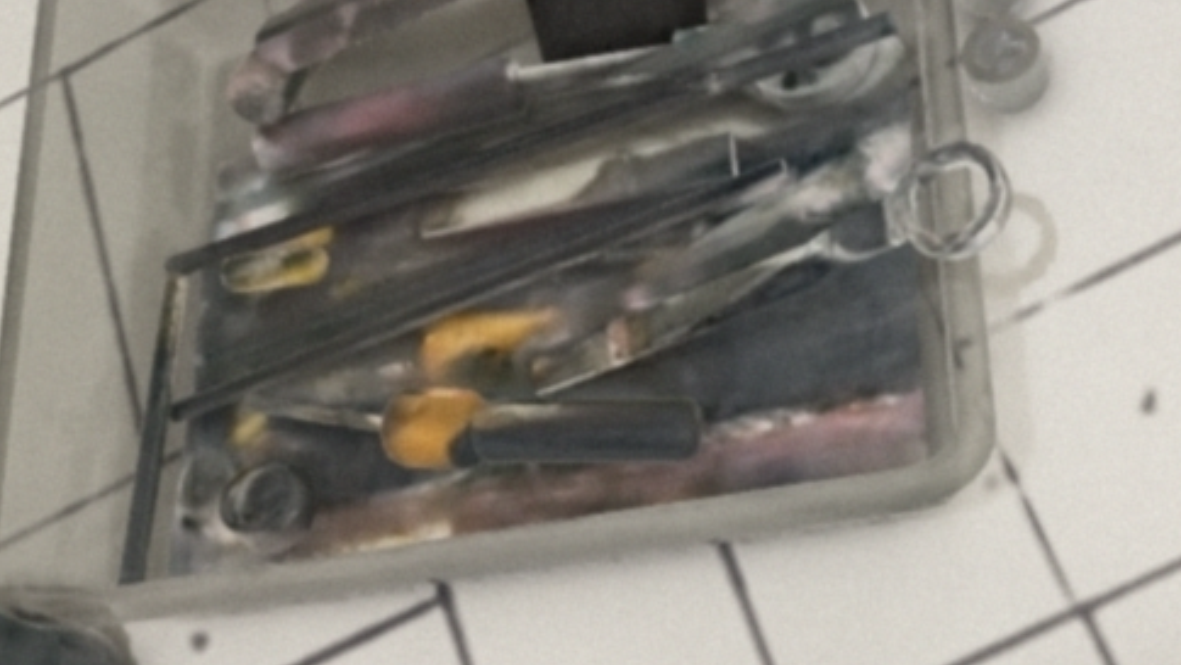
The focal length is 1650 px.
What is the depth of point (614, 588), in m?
0.567
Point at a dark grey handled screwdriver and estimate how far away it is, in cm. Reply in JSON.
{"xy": [592, 432], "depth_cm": 54.5}
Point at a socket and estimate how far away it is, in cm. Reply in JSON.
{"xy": [266, 483], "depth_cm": 58.8}
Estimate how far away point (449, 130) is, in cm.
61.7
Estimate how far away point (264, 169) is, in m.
0.630
